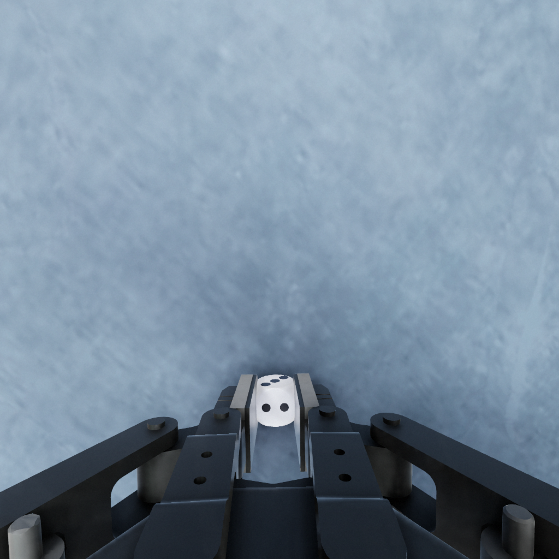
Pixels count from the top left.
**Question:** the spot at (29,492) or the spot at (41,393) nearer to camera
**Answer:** the spot at (29,492)

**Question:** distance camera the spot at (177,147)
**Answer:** 15.5 cm

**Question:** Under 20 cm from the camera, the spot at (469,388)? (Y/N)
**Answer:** Y

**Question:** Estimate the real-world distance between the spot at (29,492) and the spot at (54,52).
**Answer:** 17.0 cm

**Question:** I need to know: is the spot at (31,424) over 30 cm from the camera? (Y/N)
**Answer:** N

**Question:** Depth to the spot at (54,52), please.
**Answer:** 15.2 cm

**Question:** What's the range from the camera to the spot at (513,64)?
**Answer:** 15.5 cm

